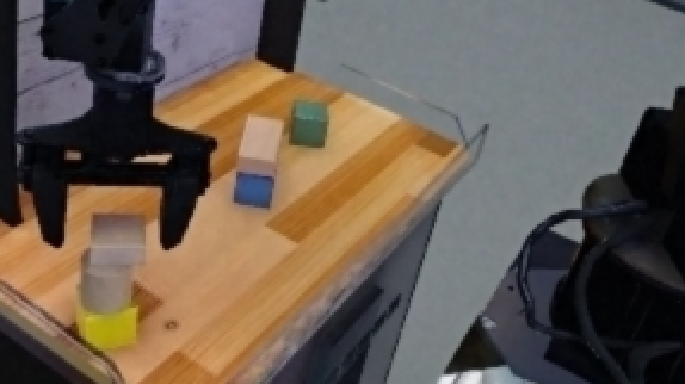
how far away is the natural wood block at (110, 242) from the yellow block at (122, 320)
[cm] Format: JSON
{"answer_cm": 5.5}
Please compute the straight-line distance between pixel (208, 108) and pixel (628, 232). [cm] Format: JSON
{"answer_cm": 40.2}
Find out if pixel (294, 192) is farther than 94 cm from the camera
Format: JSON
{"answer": false}
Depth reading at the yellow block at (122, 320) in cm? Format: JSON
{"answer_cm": 47.2}
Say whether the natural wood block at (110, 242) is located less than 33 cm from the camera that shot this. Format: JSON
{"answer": false}
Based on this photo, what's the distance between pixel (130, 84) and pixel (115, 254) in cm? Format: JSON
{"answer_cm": 11.0}
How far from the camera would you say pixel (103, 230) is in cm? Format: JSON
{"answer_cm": 45.0}
